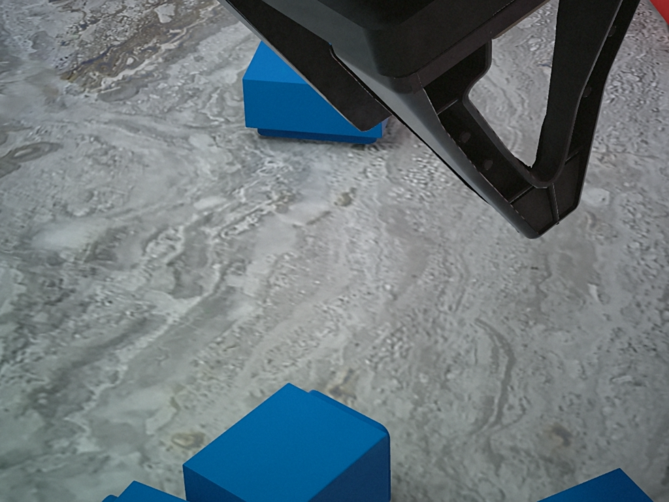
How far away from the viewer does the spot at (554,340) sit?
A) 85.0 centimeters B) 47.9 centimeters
B
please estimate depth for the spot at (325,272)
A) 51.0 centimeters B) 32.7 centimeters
A
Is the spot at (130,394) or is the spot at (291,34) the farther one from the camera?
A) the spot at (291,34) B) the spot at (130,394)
B
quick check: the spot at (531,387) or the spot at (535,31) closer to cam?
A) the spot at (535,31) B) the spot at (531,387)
B
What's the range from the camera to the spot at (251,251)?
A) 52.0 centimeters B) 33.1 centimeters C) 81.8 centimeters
A
